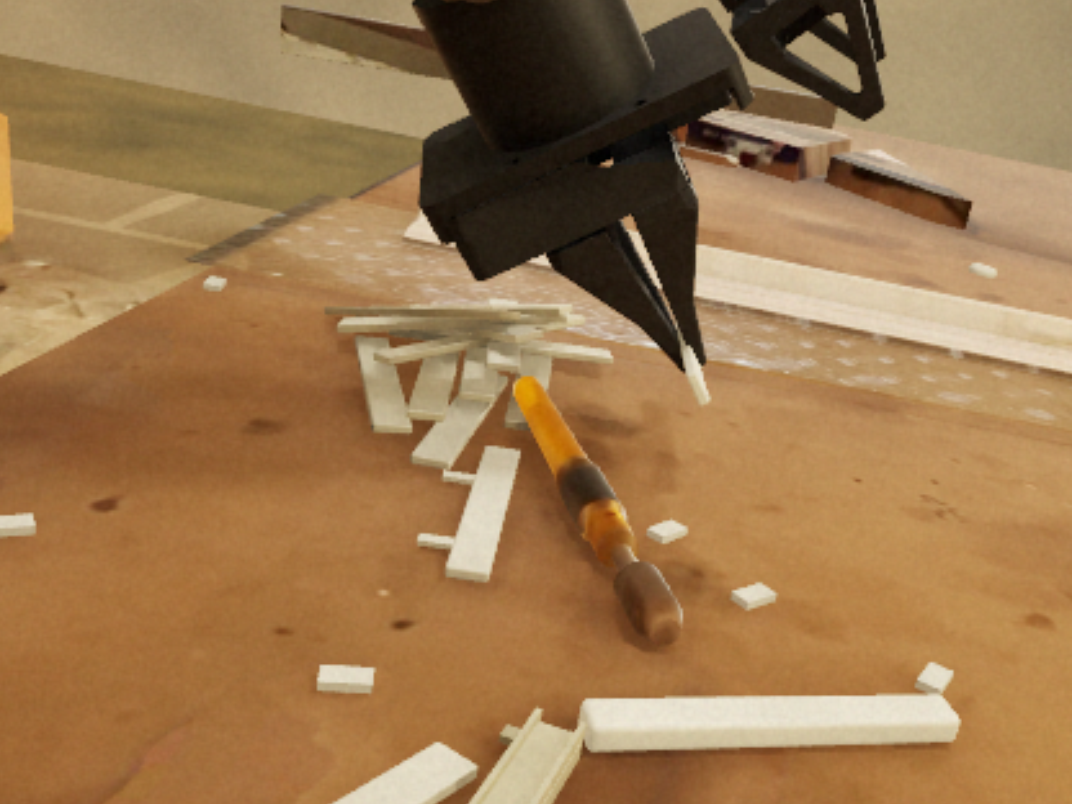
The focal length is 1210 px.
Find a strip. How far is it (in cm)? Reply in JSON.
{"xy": [542, 313], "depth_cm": 46.0}
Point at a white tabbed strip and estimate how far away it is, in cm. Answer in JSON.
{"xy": [493, 465], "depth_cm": 38.2}
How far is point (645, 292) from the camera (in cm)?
38.5
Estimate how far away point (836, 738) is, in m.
0.28
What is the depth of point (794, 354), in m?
0.56
